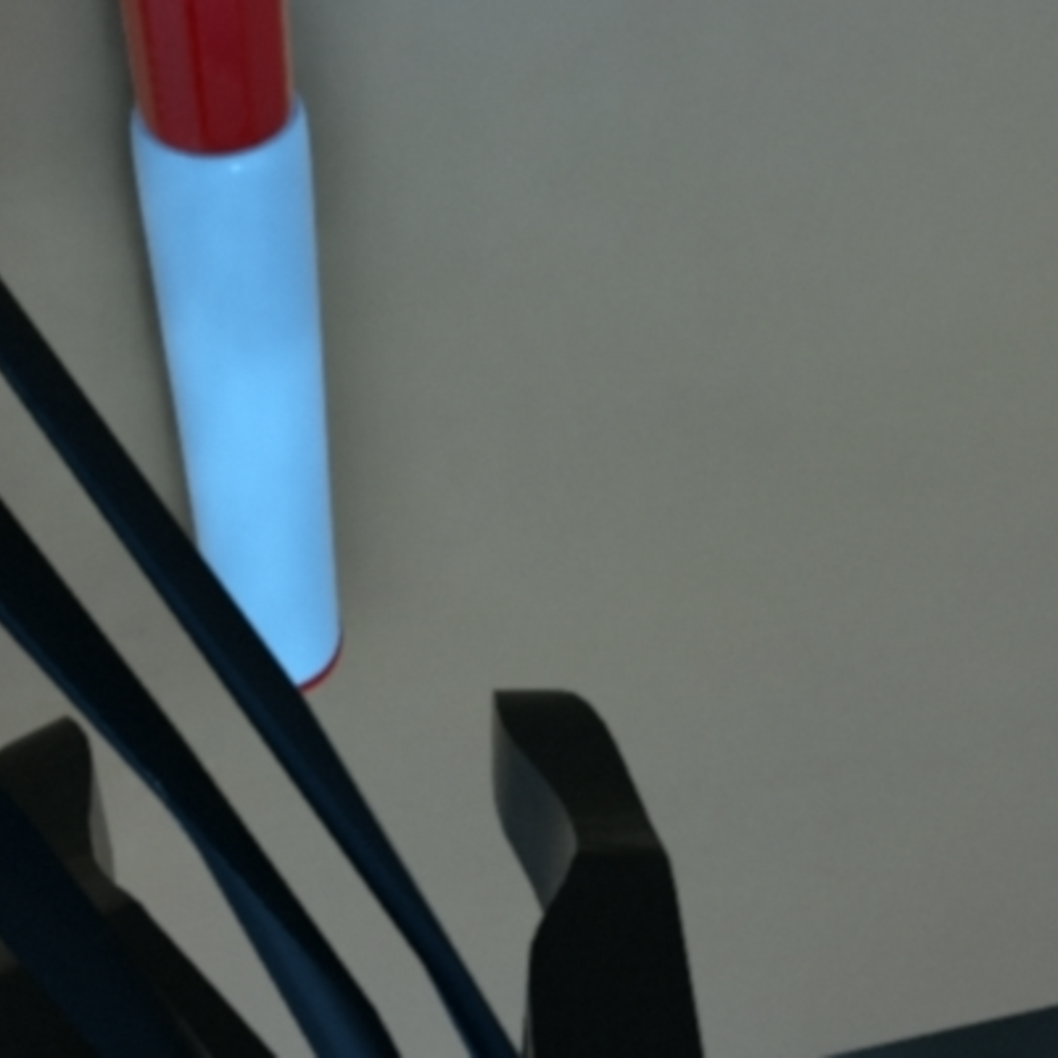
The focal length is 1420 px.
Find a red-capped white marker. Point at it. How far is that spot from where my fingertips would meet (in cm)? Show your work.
Where the fingertips would meet: at (335, 704), depth ≈ 13.2 cm
Red-capped white marker: at (278, 523), depth ≈ 17.5 cm
Forward = object depth − fingertip depth = 17.5 − 13.2 = 4.3 cm
Right of the fingertips ≈ -1.0 cm
Down from the fingertips ≈ -1.4 cm
Straight-line distance = √(forward² + right² + down²) = √(4.3² + (-1.0)² + (-1.4)²) = 4.6 cm
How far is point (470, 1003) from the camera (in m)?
0.029
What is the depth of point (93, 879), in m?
0.102
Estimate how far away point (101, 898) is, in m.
0.098
